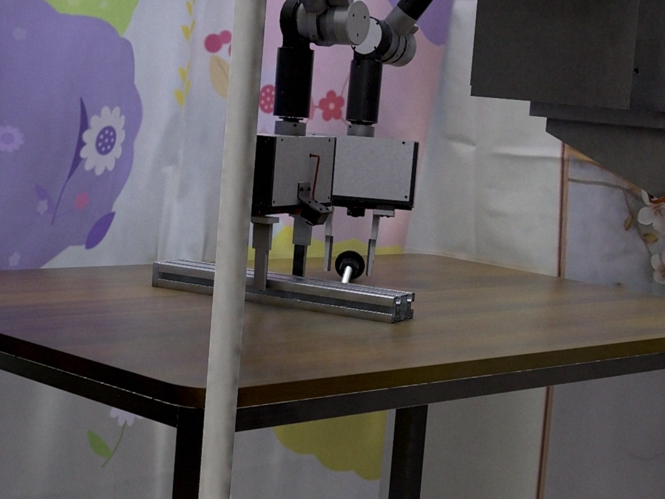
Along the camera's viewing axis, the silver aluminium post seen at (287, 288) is 6 feet out.
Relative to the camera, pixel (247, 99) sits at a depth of 4 feet.
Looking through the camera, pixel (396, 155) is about 7 feet away.
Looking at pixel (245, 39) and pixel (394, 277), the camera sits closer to pixel (245, 39).
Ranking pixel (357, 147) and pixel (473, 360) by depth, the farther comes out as pixel (357, 147).
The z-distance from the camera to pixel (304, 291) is 6 feet.
